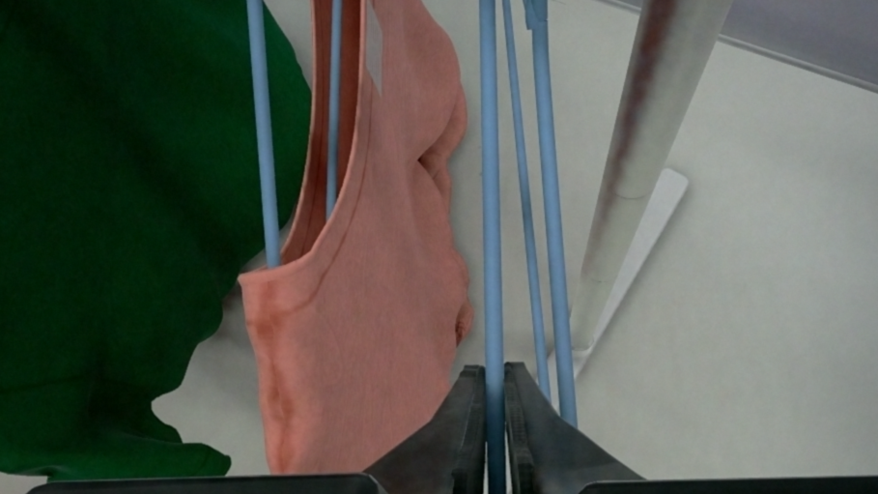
From this vantage point, how far off is the blue hanger at <276, 259>? Use cm. No need to be exact. Number only.
19
On which side, left or right, of the fingers is the blue hanger at <276, 259>?
left
